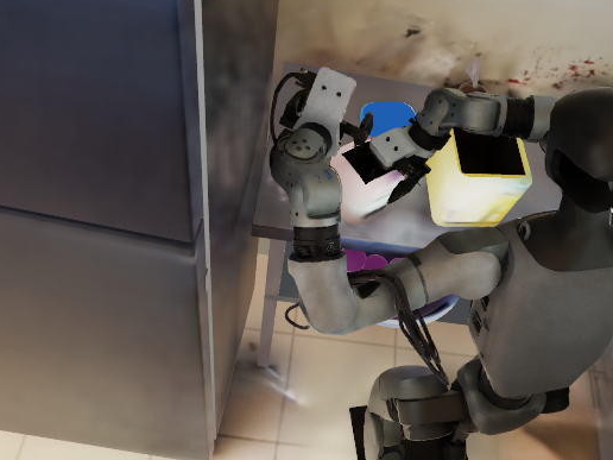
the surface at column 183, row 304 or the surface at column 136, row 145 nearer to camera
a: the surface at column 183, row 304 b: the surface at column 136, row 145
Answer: b
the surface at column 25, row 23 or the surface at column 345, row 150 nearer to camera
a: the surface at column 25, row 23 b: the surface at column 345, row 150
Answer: a
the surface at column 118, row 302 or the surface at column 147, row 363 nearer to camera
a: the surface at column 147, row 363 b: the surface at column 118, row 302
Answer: b
